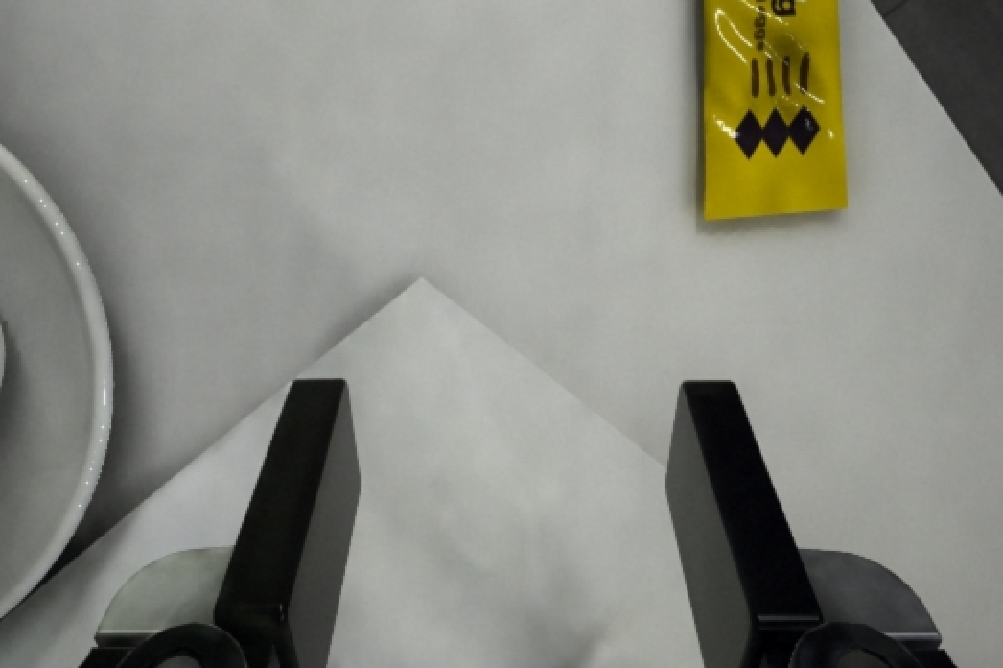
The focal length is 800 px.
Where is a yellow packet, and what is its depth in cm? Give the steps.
Position in the image: (768, 54)
Endpoints: (704, 53), (839, 52)
Size in the image = √((839 − 704)² + (53 − 52)²) = 135 px
Actual size ≈ 2.9 cm
Depth = focal length × actual size ÷ size in the image = 800 × 2.9 ÷ 135 = 17.2 cm
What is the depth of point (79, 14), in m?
0.170
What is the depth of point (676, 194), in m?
0.175
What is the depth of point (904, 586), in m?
0.082
